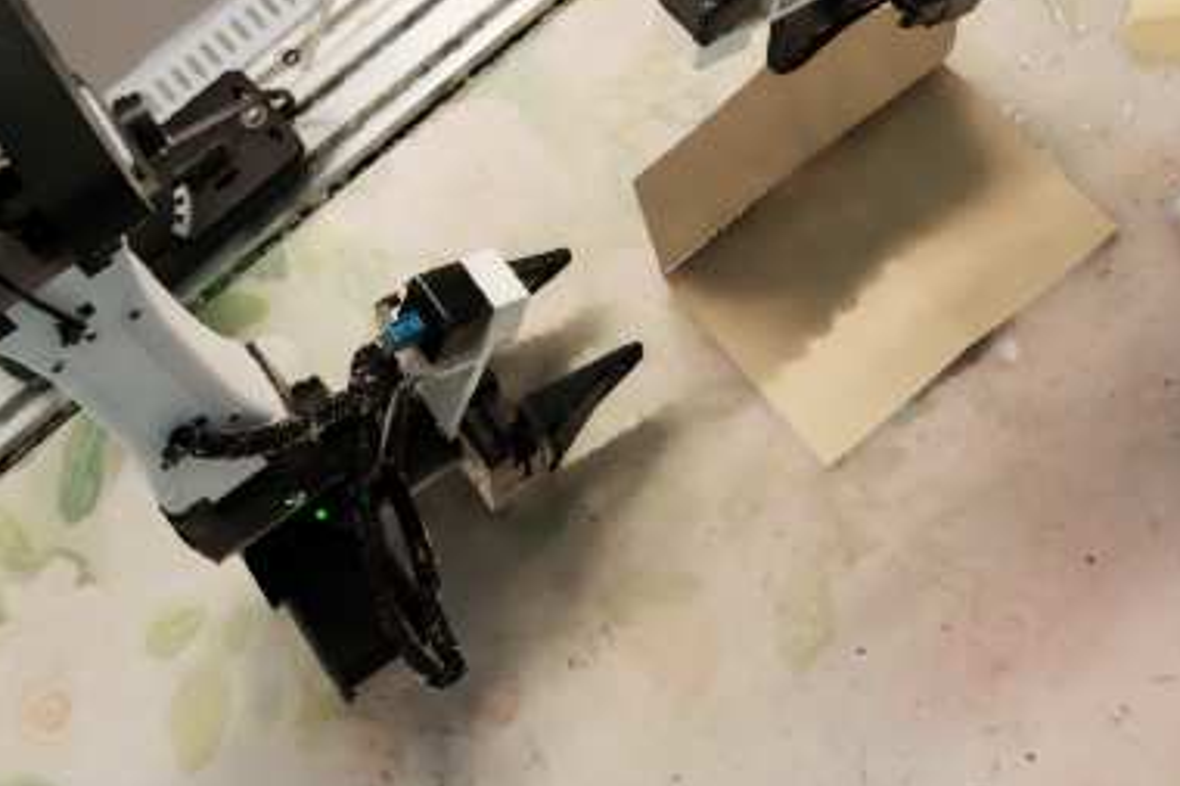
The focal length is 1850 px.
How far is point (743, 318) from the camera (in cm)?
93.8
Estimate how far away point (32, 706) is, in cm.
93.1
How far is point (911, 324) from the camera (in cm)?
91.9
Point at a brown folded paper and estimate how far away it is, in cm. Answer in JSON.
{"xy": [914, 271], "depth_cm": 92.6}
